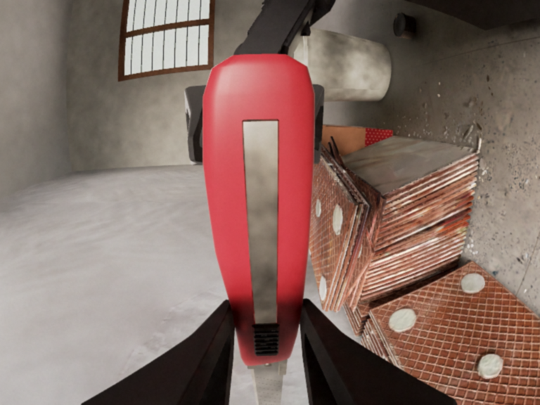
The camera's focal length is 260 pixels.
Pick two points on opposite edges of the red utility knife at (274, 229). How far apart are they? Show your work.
Physical size ≈ 2.9 cm
Edges: (211, 229), (310, 229)
Apparent size = 310 - 211 = 99 px
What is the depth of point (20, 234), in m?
0.88
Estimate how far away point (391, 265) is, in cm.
45.5
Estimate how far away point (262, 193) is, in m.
0.07
